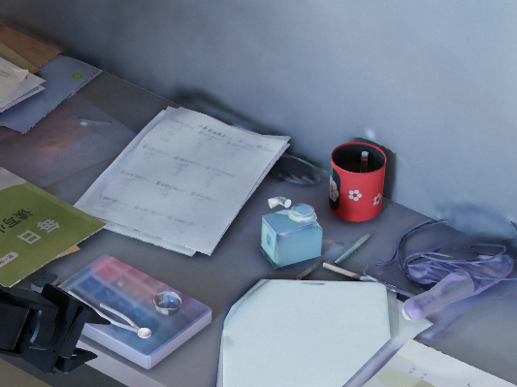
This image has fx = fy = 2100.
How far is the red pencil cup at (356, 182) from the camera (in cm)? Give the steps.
Actual span ≈ 12.2 cm
Edge pixels: (355, 221), (359, 141)
Apparent span = √((359 - 355)² + (221 - 141)²) = 80 px
Distance from the camera = focal length · actual span / apparent span = 2100 · 12.2 / 80 = 320.2 cm
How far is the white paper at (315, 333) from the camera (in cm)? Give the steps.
Actual span ≈ 23.3 cm
Edge pixels: (223, 333), (389, 333)
Apparent span = 389 - 223 = 166 px
Distance from the camera = focal length · actual span / apparent span = 2100 · 23.3 / 166 = 294.8 cm
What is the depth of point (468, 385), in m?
2.85
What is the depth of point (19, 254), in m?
3.04
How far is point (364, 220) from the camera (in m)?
3.18
